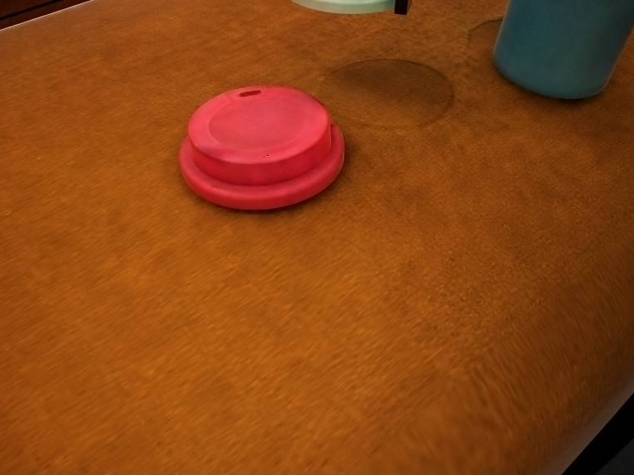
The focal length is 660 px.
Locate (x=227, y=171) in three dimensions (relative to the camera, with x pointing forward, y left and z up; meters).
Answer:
(0.351, 0.048, 0.035)

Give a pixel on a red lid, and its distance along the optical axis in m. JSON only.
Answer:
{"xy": [256, 123], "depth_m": 0.379}

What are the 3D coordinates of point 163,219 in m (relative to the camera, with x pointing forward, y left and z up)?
(0.358, 0.083, 0.010)

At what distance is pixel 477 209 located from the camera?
0.376 meters

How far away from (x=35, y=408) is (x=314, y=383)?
0.120m

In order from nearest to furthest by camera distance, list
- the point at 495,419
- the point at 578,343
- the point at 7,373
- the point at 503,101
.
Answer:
the point at 7,373 → the point at 495,419 → the point at 578,343 → the point at 503,101

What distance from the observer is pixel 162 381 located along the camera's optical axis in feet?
0.957

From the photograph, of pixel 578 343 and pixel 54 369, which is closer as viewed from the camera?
pixel 54 369

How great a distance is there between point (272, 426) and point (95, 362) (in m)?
0.085

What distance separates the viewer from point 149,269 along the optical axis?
1.094 feet

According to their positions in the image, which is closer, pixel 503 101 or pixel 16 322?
pixel 16 322

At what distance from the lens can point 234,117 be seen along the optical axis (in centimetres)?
38.2

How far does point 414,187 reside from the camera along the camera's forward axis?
379mm

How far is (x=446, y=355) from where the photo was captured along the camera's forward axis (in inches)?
12.55

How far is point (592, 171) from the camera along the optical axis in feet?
1.351

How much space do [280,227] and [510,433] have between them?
0.155 m

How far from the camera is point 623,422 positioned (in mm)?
792

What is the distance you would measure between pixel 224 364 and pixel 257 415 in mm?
29
